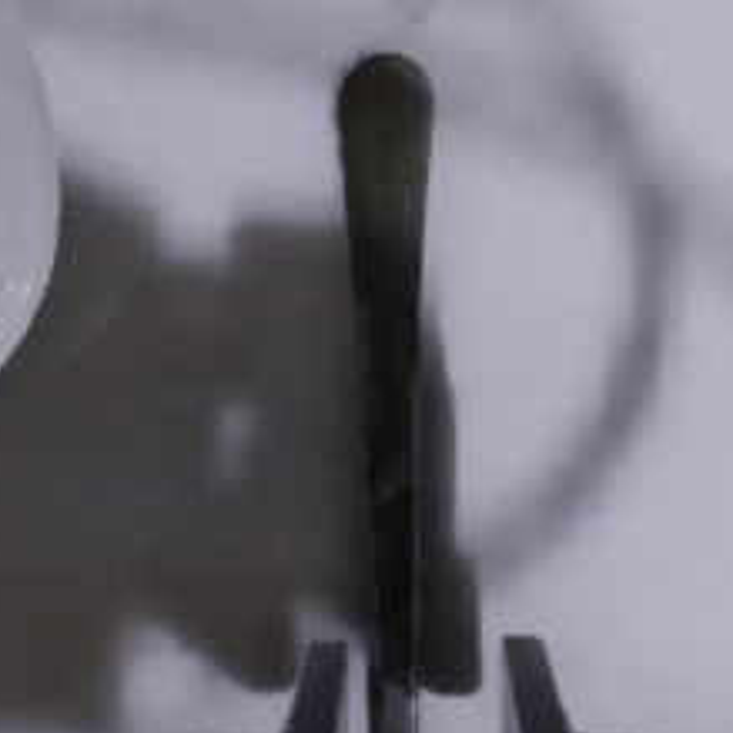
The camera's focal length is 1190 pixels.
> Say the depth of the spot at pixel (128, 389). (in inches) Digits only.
7.6
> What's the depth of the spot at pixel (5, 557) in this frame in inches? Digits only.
7.8
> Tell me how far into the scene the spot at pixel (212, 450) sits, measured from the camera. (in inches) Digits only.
7.6
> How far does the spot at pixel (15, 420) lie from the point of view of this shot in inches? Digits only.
7.7
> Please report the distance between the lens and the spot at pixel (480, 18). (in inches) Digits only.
7.1
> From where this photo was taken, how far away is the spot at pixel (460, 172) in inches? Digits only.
7.3
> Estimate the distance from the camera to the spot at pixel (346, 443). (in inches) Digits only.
7.6
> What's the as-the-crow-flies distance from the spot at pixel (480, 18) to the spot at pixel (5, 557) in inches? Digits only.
4.5
